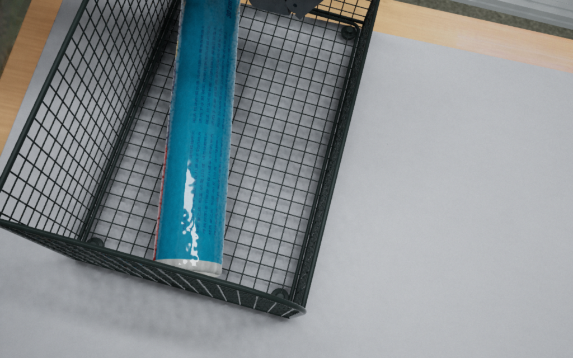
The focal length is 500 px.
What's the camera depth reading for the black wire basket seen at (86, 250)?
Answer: Looks like 0.323 meters.
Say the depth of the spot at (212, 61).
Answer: Depth: 0.452 meters.
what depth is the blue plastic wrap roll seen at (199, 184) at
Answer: Its depth is about 0.416 meters.
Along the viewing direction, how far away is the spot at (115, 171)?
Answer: Maybe 0.482 meters.
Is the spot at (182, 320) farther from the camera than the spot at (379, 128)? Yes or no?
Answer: no
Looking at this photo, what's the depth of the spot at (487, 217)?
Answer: Estimated at 0.497 meters.
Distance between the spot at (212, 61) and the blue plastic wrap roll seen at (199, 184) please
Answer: Roughly 0.116 meters.
